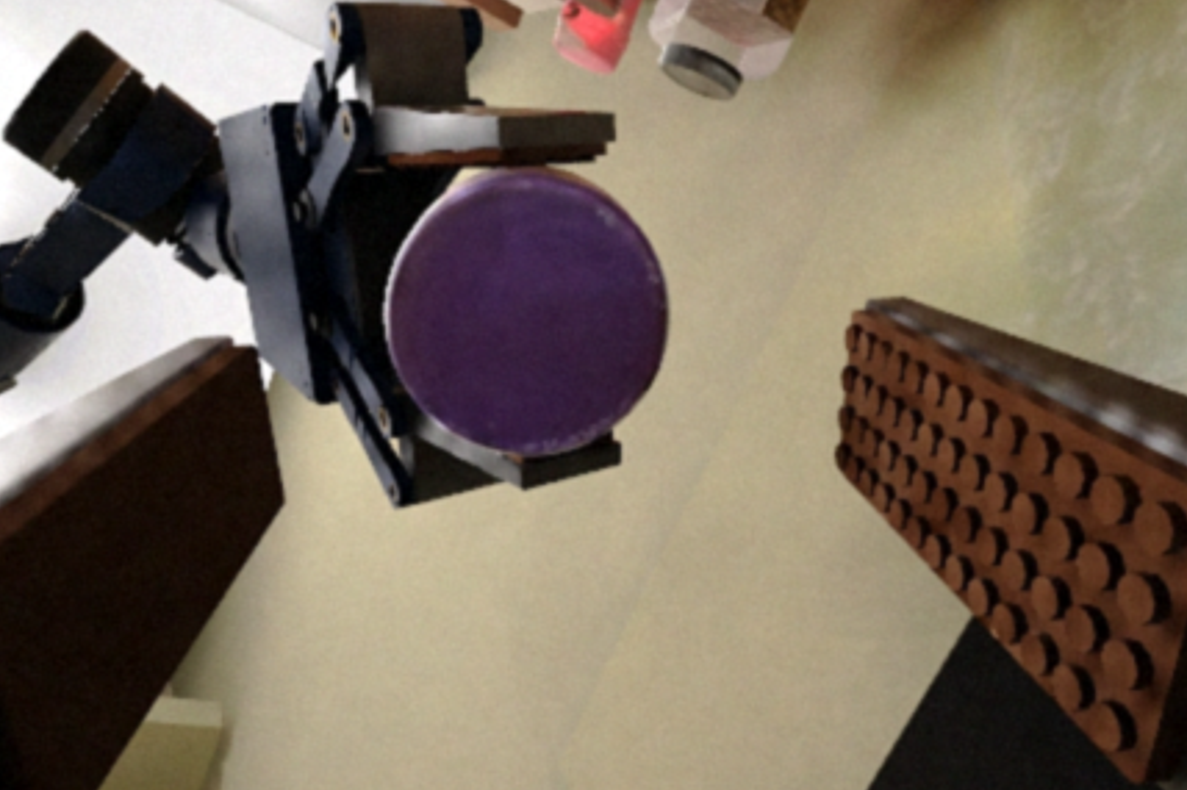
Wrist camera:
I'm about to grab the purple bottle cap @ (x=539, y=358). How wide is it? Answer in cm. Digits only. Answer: 4.7
